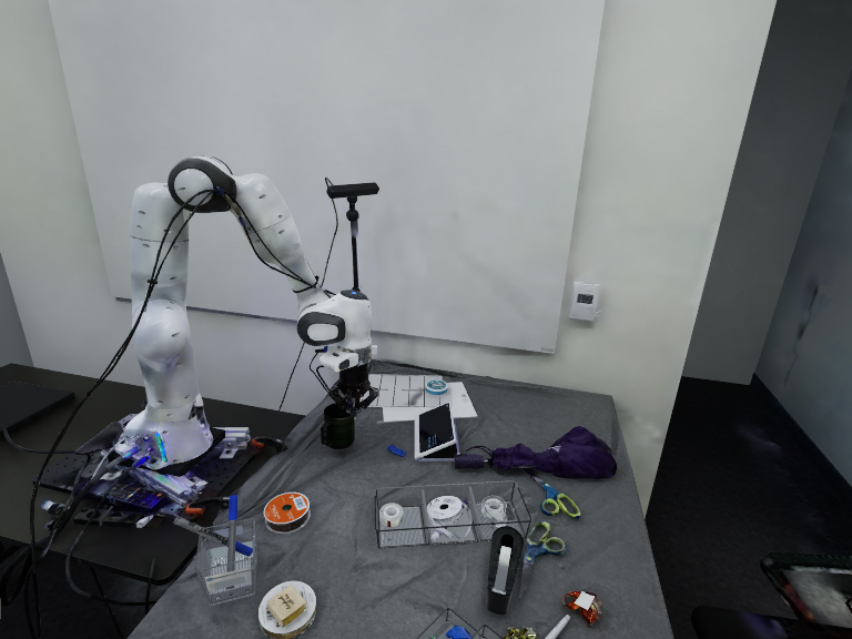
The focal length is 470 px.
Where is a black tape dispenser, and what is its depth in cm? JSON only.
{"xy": [506, 575], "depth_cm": 88.6}
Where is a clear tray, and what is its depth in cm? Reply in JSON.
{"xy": [460, 531], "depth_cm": 100.3}
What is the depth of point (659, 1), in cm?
122.8
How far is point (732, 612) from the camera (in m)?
1.176
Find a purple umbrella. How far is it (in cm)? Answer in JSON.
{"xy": [567, 455], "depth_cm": 121.4}
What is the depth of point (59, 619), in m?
1.574
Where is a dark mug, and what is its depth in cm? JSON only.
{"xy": [334, 428], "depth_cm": 123.4}
